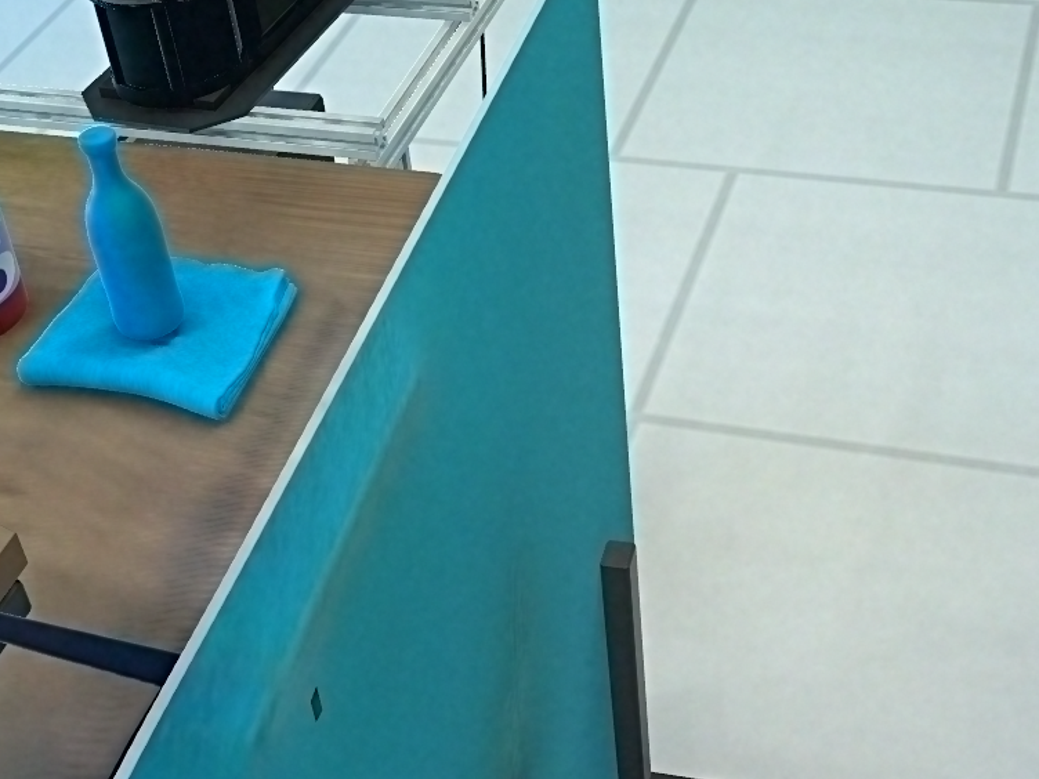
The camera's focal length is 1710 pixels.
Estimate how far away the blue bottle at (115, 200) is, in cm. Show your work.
Real size ≈ 10.8 cm
Opposite edges: (92, 127), (158, 336)
Size in pixels = √((158 − 92)² + (336 − 127)²) = 219 px
Distance from the camera = focal length × real size ÷ size in pixels = 1710 × 10.8 ÷ 219 = 84.3 cm
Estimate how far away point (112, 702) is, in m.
0.679
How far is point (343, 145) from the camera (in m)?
1.076
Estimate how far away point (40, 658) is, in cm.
70.1
